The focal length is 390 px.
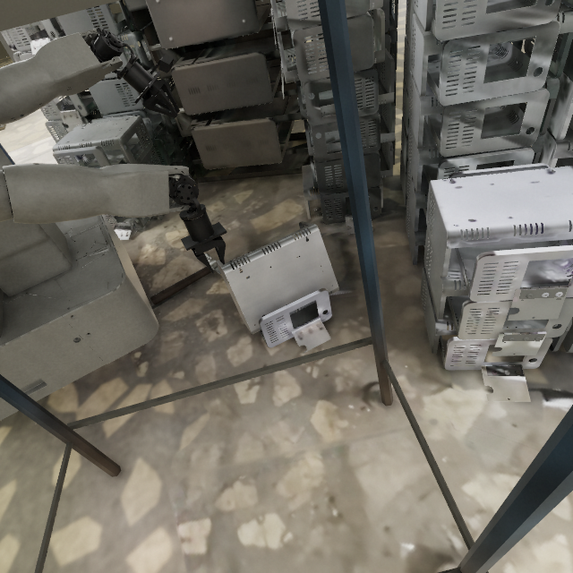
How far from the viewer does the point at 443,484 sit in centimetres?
55.1

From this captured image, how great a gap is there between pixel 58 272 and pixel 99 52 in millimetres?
562

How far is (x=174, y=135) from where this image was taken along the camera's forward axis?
151.1 centimetres

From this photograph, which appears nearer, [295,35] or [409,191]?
[295,35]

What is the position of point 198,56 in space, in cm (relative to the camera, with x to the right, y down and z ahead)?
(-33.3, -86.7, 146.5)

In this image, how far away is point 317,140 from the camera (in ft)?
3.56

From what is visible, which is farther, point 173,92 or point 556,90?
point 173,92

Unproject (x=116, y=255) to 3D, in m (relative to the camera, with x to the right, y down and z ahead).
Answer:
(-0.415, -0.076, 0.949)

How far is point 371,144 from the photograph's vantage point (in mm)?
1097

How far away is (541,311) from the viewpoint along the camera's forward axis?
26.63 inches

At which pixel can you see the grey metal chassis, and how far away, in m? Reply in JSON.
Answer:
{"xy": [255, 300], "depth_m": 0.937}

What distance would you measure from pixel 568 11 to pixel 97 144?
1.26m

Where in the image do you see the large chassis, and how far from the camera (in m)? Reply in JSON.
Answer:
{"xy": [235, 83], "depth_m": 1.262}

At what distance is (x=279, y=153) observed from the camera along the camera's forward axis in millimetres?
1412

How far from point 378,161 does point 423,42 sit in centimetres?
42.0

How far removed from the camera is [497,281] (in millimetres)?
646

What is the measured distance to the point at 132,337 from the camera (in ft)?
3.12

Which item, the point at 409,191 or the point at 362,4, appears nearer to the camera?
the point at 362,4

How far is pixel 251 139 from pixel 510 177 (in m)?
0.91
